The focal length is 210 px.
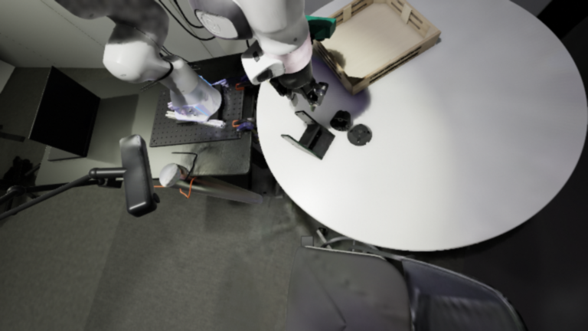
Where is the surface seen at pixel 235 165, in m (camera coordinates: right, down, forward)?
(-0.240, 0.002, 0.872)

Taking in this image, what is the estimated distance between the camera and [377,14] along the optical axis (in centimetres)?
74.4

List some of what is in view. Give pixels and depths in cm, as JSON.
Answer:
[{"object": "black tapered cylinder", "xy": [341, 125], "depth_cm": 65.8}, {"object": "black bracket", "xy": [318, 149], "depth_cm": 65.7}]

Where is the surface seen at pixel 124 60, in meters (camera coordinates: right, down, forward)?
(-0.446, -0.277, 0.559)

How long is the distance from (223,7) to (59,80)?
45.94 inches

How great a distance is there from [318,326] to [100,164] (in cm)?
122.6

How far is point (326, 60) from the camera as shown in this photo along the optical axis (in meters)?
0.726

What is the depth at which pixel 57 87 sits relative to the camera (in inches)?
36.94

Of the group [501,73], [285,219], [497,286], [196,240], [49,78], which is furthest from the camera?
[196,240]

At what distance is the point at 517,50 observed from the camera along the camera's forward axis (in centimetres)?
61.4

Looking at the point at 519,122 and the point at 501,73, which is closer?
the point at 519,122

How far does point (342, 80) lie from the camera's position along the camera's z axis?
689 millimetres

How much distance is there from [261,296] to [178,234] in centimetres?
89.7

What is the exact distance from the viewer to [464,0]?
2.263ft

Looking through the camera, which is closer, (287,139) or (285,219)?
(287,139)

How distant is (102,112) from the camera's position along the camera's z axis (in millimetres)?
1132

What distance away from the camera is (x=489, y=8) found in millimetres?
665

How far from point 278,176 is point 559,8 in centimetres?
145.2
